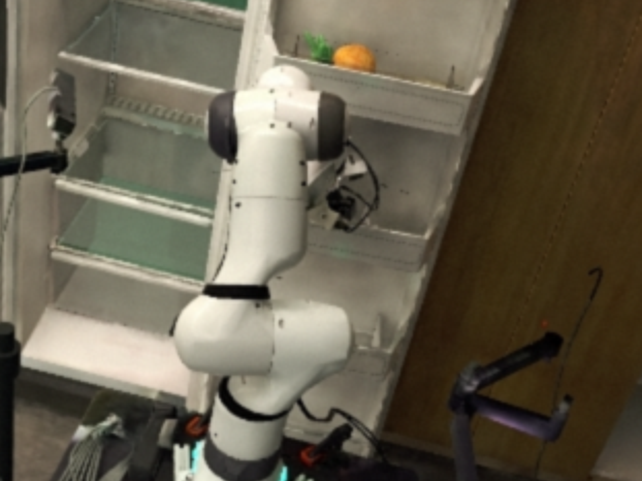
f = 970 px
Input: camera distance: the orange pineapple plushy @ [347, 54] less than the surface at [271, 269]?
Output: No
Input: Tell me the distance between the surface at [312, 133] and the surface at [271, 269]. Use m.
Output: 0.22m
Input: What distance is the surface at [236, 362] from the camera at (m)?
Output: 1.31m
